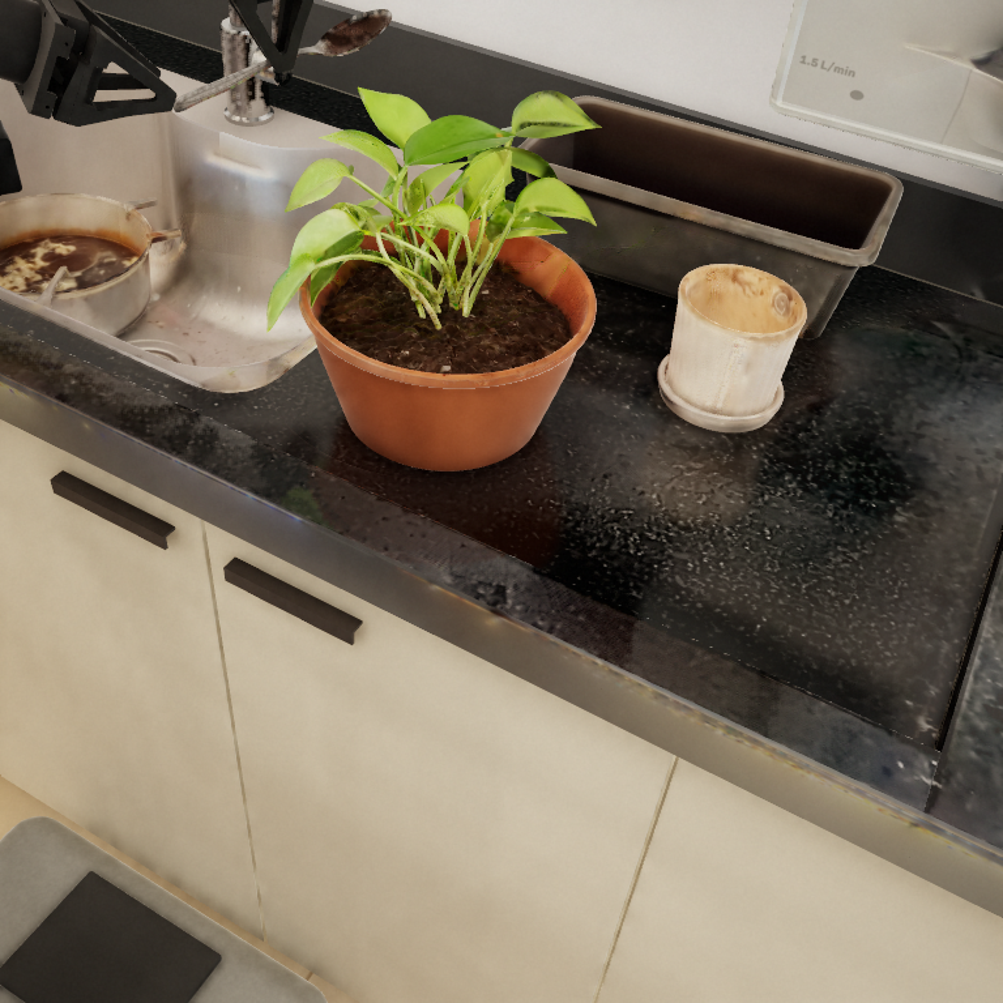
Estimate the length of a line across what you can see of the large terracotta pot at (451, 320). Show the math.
True size ≈ 24.3 cm
Edge pixels: (427, 469), (437, 120)
Size in the image = sqrt((437 - 427)^2 + (469 - 120)^2) = 349 px
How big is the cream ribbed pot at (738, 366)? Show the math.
True size ≈ 13.4 cm
Edge pixels: (710, 429), (751, 267)
Size in the image = sqrt((751 - 710)^2 + (429 - 267)^2) = 167 px
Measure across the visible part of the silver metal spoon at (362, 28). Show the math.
True size ≈ 7.3 cm
Edge pixels: (312, 54), (391, 15)
Size in the image = sqrt((391 - 312)^2 + (54 - 15)^2) = 88 px
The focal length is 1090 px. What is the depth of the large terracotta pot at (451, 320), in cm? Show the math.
Depth = focal length * true size / size in the image = 1090 * 24.3 / 349 = 75.9 cm
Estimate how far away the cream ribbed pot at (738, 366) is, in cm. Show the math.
Depth = focal length * true size / size in the image = 1090 * 13.4 / 167 = 87.5 cm
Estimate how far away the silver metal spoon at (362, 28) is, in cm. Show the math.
Depth = focal length * true size / size in the image = 1090 * 7.3 / 88 = 90.4 cm
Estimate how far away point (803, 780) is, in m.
0.635
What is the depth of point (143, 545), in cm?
91.5
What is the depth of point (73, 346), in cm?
88.6
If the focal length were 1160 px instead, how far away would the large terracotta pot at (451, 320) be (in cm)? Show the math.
Depth = focal length * true size / size in the image = 1160 * 24.3 / 349 = 80.8 cm
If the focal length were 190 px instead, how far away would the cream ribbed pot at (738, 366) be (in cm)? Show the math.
Depth = focal length * true size / size in the image = 190 * 13.4 / 167 = 15.2 cm
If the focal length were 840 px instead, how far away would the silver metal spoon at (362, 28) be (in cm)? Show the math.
Depth = focal length * true size / size in the image = 840 * 7.3 / 88 = 69.7 cm
